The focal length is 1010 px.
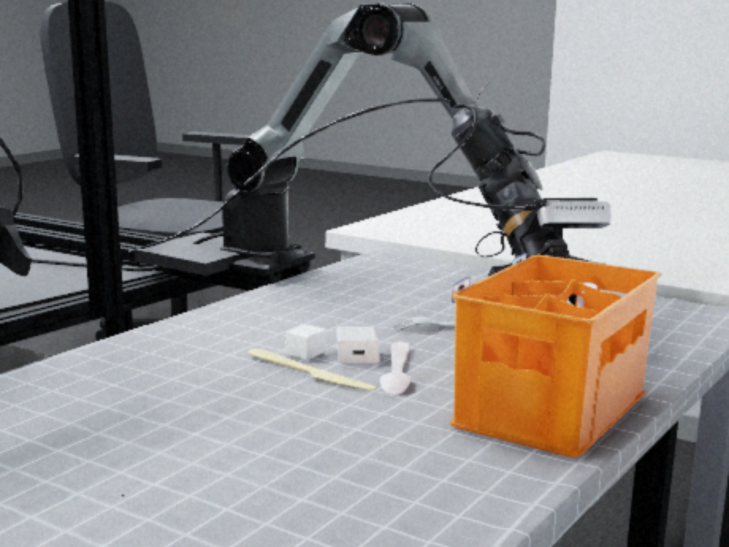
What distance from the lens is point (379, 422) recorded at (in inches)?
37.99

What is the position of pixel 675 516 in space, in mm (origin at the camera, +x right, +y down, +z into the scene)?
(708, 553, 2325)

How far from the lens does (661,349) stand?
1.191 m

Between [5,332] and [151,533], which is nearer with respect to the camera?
[151,533]

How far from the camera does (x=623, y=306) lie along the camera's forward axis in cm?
92.7

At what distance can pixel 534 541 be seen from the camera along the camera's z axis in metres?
0.769

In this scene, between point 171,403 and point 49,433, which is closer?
point 49,433

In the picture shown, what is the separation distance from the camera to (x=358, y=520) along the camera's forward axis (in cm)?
77.8

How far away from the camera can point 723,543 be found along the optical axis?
221.1 cm

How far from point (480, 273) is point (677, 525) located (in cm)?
108.6

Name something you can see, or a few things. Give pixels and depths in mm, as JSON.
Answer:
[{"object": "yellow knife", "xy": [271, 359], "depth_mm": 1116}, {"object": "pink spoon", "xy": [400, 382], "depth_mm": 1044}, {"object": "orange cutlery holder", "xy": [501, 367], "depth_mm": 913}, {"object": "white power adapter", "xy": [347, 338], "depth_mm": 1119}]

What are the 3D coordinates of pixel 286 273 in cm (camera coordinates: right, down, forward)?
(-11.8, 0.0, 151.6)

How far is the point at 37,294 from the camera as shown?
1386mm

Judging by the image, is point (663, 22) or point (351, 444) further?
point (663, 22)

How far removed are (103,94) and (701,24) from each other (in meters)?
1.747

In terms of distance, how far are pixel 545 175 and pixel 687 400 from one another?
4.235 ft

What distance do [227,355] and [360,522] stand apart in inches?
16.06

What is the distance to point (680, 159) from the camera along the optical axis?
101.51 inches
